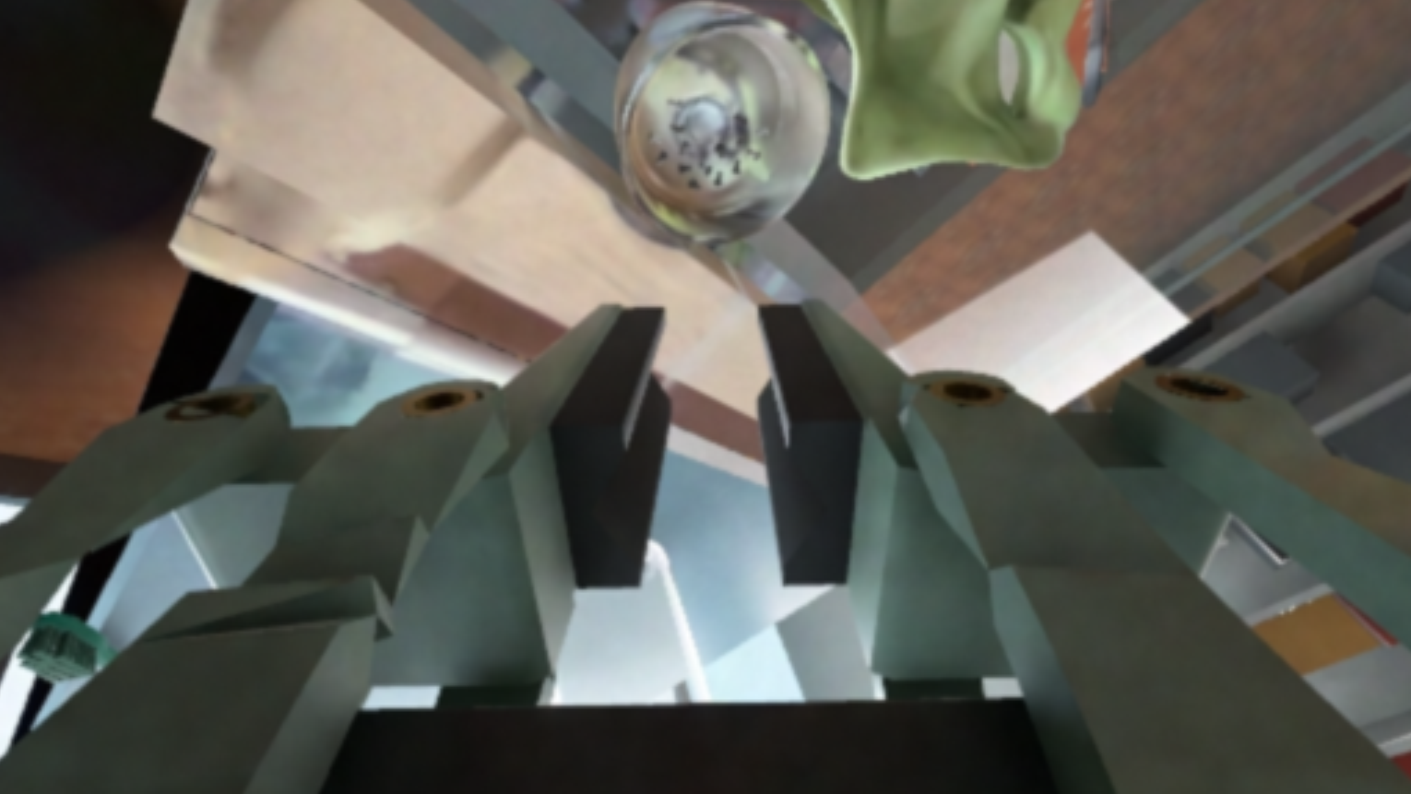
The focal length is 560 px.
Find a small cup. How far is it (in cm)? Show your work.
Position in the image: (720, 53)
Edges: (614, 121), (830, 121)
Apparent span = 830 - 614 = 216 px
Real span ≈ 5.0 cm
Distance from the camera = focal length * real span / apparent span = 560 * 5.0 / 216 = 13.0 cm
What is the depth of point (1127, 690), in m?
0.021
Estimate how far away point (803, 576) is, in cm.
6.4
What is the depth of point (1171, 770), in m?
0.018
